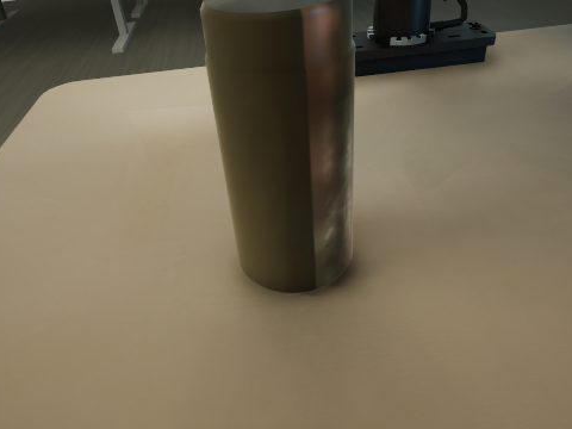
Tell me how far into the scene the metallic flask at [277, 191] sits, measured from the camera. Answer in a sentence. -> I'd say 248 mm.
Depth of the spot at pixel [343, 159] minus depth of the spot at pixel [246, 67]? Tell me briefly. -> by 39 mm
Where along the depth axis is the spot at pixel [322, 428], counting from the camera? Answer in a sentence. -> It's roughly 224 mm from the lens.
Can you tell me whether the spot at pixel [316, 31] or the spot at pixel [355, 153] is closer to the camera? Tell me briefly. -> Should be the spot at pixel [316, 31].
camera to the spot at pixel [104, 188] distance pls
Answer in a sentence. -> The depth is 403 mm.
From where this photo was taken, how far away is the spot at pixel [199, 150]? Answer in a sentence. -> It's roughly 445 mm from the lens.
